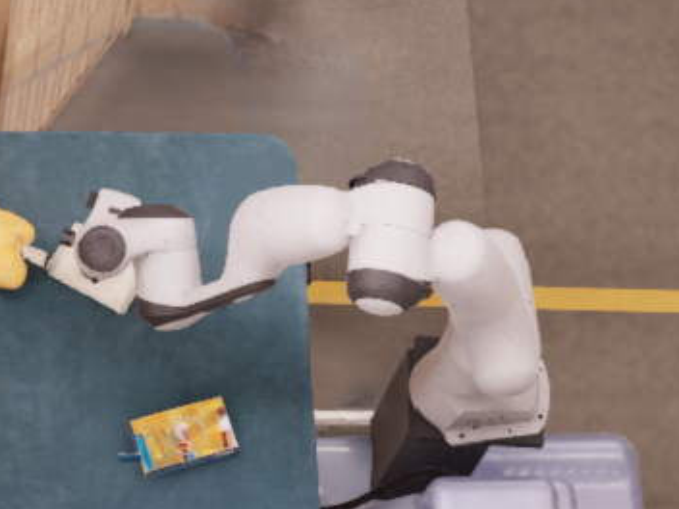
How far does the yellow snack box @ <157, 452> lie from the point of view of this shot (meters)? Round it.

about 4.5 m

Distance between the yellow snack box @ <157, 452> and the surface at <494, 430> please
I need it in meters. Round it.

about 0.5 m

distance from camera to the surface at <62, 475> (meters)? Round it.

about 4.5 m

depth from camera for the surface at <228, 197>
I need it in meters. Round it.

about 4.7 m

